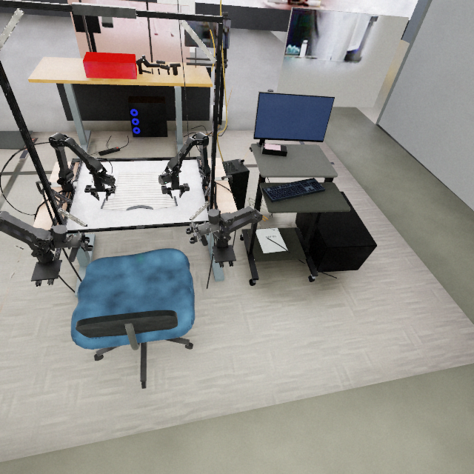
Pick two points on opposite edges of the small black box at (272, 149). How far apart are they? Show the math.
Real size ≈ 19.6 cm
Edges: (261, 148), (287, 151)
Apparent size = √((287 - 261)² + (151 - 148)²) = 26 px
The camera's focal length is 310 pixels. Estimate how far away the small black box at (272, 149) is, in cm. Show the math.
Depth = focal length × real size / apparent size = 310 × 19.6 / 26 = 233.7 cm
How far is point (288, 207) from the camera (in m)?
2.05
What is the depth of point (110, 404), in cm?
186.6
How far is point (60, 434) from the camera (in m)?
1.73
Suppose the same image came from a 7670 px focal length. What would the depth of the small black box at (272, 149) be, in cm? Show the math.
Depth = focal length × real size / apparent size = 7670 × 19.6 / 26 = 5782.0 cm
